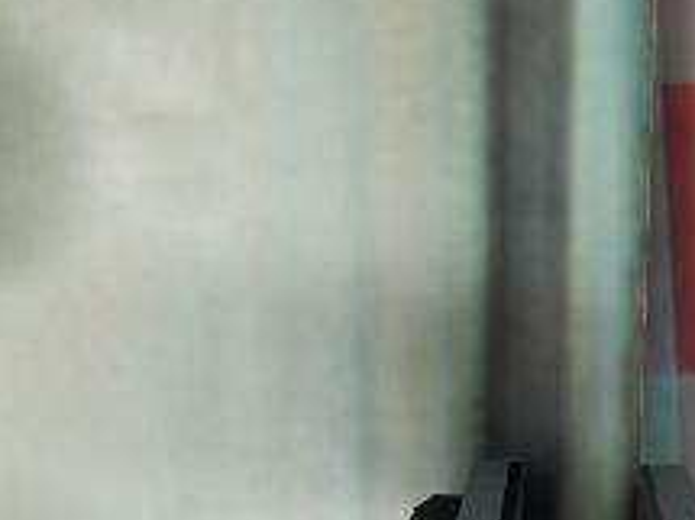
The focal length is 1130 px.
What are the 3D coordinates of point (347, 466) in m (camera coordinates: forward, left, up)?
(0.162, 0.000, -0.029)

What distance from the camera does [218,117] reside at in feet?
0.517

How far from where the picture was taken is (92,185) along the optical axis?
0.162 metres

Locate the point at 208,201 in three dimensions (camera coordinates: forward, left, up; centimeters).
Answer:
(16.0, 1.8, 0.7)

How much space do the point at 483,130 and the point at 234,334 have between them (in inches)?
1.75

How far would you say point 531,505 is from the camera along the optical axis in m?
0.150

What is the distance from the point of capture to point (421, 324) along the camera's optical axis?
157 mm

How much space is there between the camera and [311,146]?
156 millimetres

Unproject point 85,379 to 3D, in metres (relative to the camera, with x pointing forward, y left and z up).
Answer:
(0.168, 0.035, -0.017)

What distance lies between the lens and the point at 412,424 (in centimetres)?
16.0

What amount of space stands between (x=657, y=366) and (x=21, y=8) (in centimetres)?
9.5

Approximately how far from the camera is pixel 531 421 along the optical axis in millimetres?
149

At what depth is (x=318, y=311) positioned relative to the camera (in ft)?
0.523

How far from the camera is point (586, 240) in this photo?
137 mm
